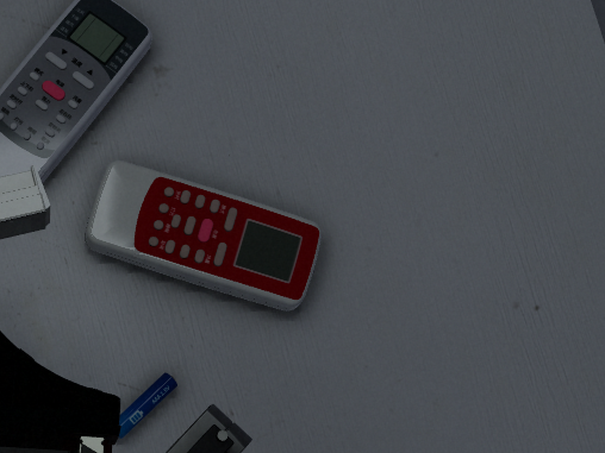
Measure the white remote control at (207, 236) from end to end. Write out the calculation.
Physical span ≈ 12.8 cm
Opposite edges: (93, 201), (314, 270)
Span in pixels = √((314 - 93)² + (270 - 201)²) = 232 px
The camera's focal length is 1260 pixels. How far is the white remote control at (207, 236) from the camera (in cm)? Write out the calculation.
Distance = focal length · physical span / span in pixels = 1260 · 12.8 / 232 = 69.5 cm
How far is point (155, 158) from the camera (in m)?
0.720
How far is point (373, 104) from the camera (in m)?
0.735
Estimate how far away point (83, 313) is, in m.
0.700
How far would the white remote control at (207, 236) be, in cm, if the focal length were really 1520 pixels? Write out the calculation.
Distance = focal length · physical span / span in pixels = 1520 · 12.8 / 232 = 83.9 cm
